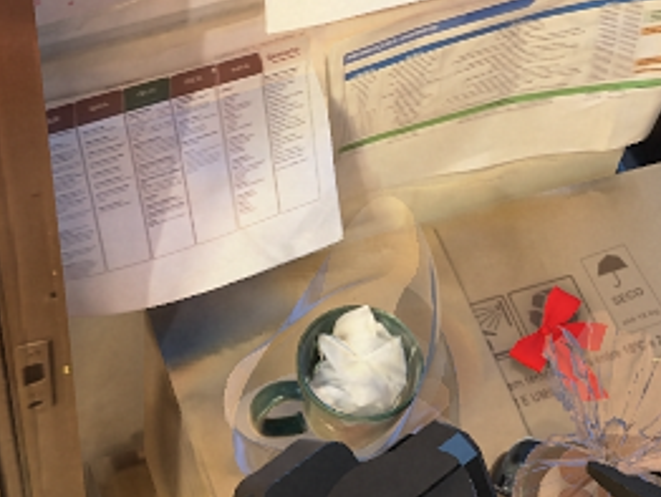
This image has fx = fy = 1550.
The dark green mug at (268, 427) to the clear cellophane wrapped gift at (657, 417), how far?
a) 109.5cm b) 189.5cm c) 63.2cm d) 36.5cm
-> d)
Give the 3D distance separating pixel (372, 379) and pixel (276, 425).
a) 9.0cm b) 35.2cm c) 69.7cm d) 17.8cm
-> a)
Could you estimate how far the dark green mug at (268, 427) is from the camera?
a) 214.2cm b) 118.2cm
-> b)
